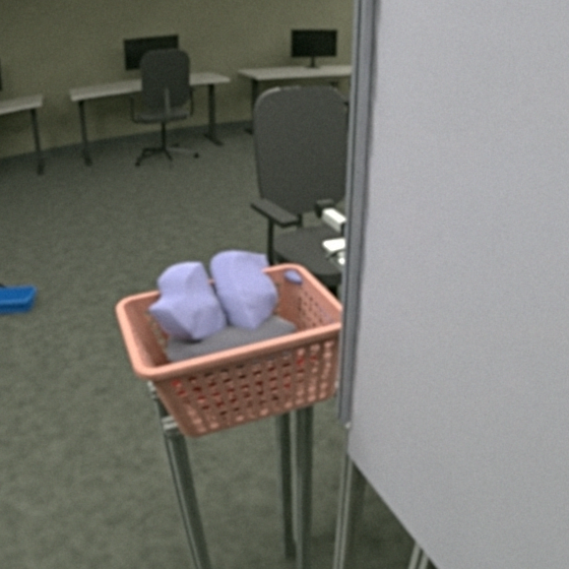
sensor-to-laundry basket at column 313, row 393 distance - 102 cm.
the spot at column 247, row 371 observed depth - 94 cm.
closer to viewer the spot at column 369, row 46 vs the spot at column 162, row 517 - The spot at column 369, row 46.
nearest pick (the spot at column 470, row 202, the spot at column 522, row 44) - The spot at column 522, row 44.
estimated depth of the spot at column 437, row 480 - 75 cm.
the spot at column 266, row 164 z-depth - 230 cm.
